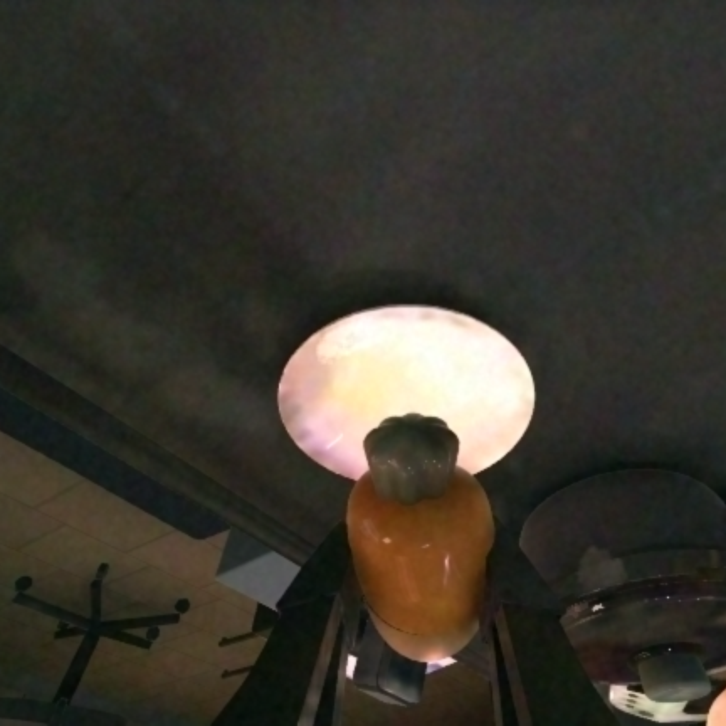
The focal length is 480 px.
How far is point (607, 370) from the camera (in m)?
0.196
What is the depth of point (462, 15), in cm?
12.0
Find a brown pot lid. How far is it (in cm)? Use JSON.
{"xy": [651, 639], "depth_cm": 20.1}
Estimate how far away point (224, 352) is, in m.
0.189
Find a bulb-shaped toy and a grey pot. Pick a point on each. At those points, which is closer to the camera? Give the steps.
Bulb-shaped toy: at (417, 604), depth ≈ 10.5 cm
Grey pot: at (610, 540), depth ≈ 20.4 cm
Comparison: 10.5 < 20.4
Closer: bulb-shaped toy
